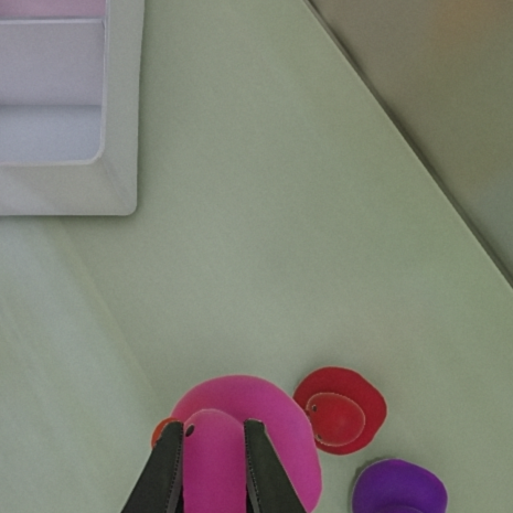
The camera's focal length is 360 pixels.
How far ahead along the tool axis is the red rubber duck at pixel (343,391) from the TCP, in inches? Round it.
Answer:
around 3 in
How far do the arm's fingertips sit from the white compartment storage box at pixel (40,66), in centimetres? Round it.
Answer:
around 22 cm
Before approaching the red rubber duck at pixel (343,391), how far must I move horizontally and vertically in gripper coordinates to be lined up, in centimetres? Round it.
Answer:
right by 7 cm, then down by 7 cm
